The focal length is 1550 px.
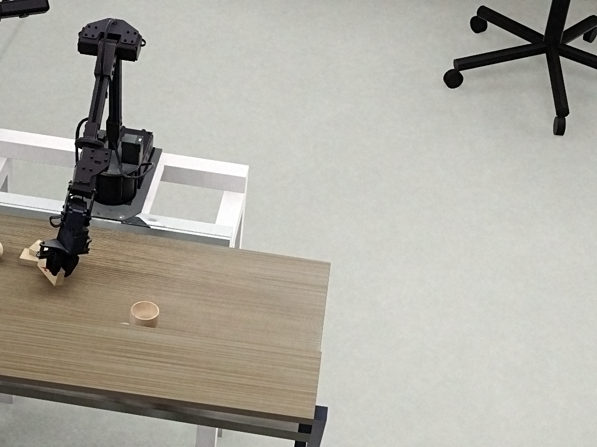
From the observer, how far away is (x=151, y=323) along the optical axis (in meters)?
2.539

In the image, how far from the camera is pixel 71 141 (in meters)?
3.024

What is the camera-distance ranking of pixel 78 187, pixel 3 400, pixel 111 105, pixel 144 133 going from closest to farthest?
pixel 78 187, pixel 111 105, pixel 144 133, pixel 3 400

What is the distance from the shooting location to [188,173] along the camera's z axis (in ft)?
9.829

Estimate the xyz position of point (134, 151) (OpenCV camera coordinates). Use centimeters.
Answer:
(-29.8, -13.1, 282.0)

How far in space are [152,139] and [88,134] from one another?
0.419 m

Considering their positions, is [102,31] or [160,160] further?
[160,160]

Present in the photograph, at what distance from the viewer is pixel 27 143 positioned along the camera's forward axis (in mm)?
3004

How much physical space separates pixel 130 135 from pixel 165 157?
0.192 metres

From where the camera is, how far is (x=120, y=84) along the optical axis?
8.967ft

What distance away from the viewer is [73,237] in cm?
255.9

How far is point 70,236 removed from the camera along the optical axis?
256.7 cm

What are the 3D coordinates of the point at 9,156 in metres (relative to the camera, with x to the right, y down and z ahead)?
(-0.564, -0.131, 3.023)

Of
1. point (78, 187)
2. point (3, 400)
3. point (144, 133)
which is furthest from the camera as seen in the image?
point (3, 400)

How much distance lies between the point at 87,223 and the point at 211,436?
81.9 centimetres

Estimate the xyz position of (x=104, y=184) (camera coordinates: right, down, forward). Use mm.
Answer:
(-355, -71, 2840)

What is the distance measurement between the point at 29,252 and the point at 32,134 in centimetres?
40.4

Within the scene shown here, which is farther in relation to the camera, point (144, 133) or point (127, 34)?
point (144, 133)

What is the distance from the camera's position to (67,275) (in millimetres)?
2632

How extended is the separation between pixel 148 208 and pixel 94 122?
1.097 feet

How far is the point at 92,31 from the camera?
2624 mm

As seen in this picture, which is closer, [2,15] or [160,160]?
[2,15]

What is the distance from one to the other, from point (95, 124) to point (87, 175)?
9.1 cm
